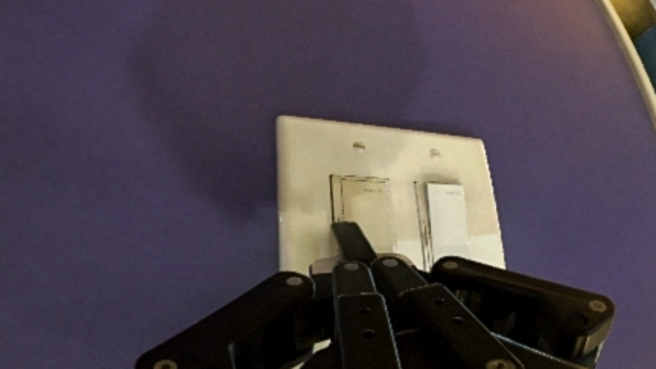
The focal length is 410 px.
The white light switch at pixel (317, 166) is located 3.7 cm from the end effector's fingertips.
The light switch paddle at pixel (451, 214) lies roughly 6.5 cm from the fingertips.
